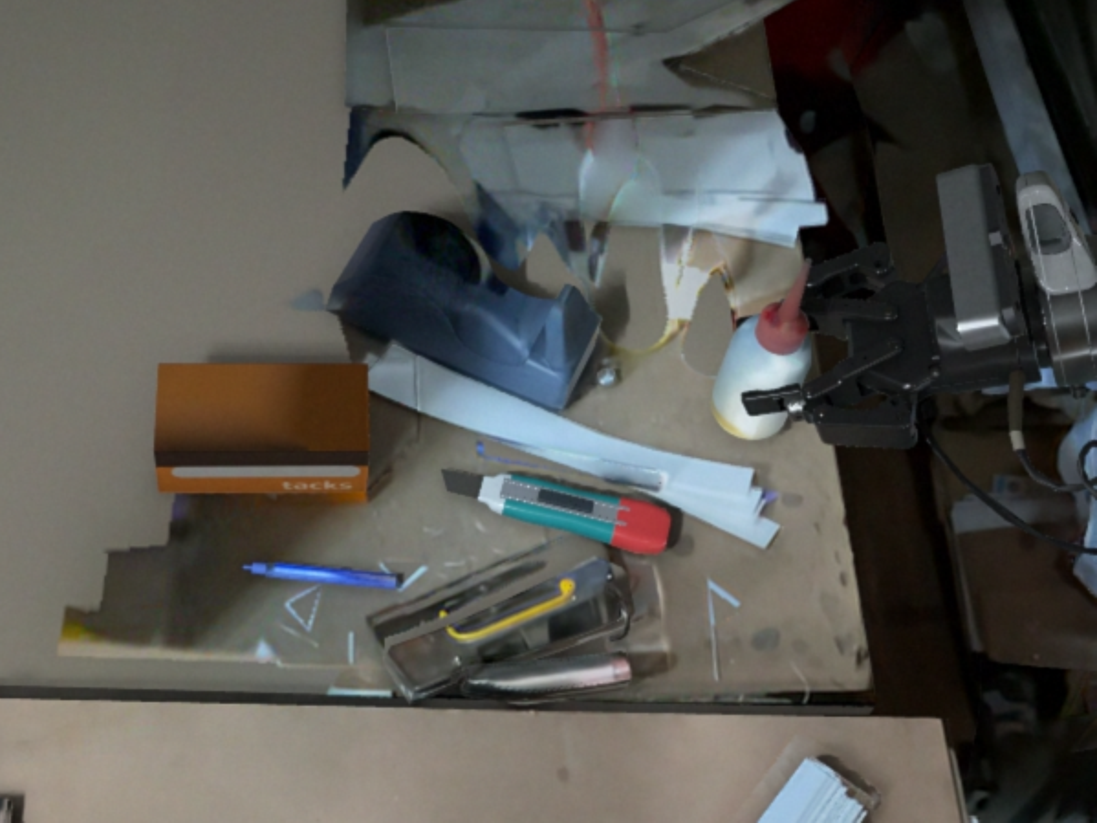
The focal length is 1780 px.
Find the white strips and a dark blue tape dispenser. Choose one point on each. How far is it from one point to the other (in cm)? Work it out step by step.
White strips: pixel (718, 495), depth ~ 116.9 cm
Dark blue tape dispenser: pixel (425, 294), depth ~ 116.7 cm
Gap across the image ~ 23.4 cm
Depth gap = 116.9 - 116.7 = 0.2 cm
Total distance = sqrt(gap across the image**2 + depth gap**2) = sqrt(23.4**2 + 0.2**2) = 23.4 cm
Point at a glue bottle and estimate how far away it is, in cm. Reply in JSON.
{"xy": [751, 360], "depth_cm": 112.1}
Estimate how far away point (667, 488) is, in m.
1.170
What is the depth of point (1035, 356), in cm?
106.3
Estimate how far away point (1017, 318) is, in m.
1.004
